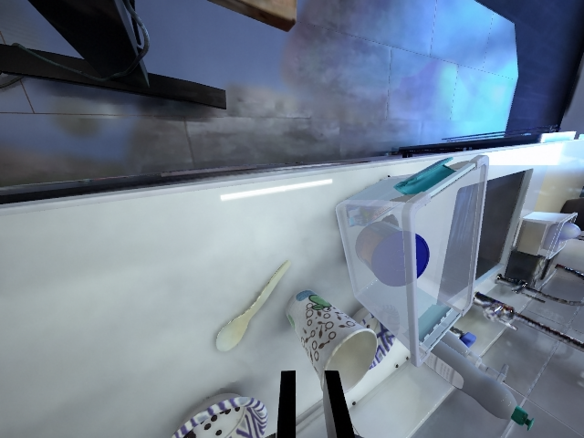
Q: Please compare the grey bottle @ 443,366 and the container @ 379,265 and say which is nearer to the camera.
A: the container
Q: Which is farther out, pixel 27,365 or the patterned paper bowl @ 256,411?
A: the patterned paper bowl @ 256,411
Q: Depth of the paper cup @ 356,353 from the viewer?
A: 26.9 centimeters
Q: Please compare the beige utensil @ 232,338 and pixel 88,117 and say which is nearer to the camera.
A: the beige utensil @ 232,338
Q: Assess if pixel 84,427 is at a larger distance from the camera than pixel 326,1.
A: no
